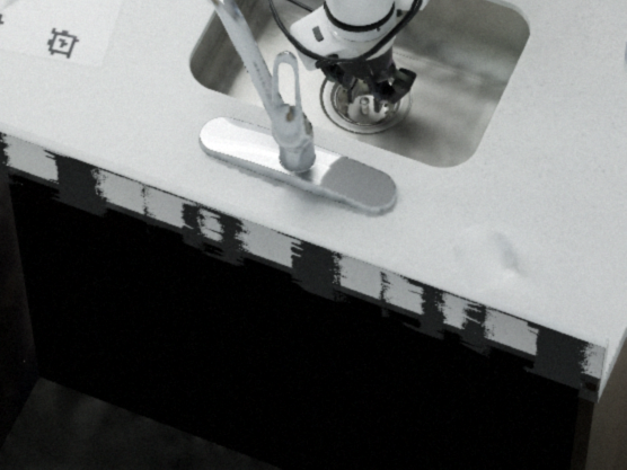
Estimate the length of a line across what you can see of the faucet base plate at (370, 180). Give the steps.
Real size ≈ 25.7 cm
Edge pixels: (200, 128), (396, 198)
Size in the image = √((396 - 200)² + (198 - 128)²) = 208 px
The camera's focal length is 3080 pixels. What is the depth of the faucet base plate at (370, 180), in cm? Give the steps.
Depth = focal length · real size / size in the image = 3080 · 25.7 / 208 = 380.6 cm
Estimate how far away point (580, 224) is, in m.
3.67
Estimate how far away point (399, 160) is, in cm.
373.8
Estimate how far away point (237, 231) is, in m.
3.61
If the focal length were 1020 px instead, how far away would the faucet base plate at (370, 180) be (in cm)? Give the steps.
Depth = focal length · real size / size in the image = 1020 · 25.7 / 208 = 126.0 cm
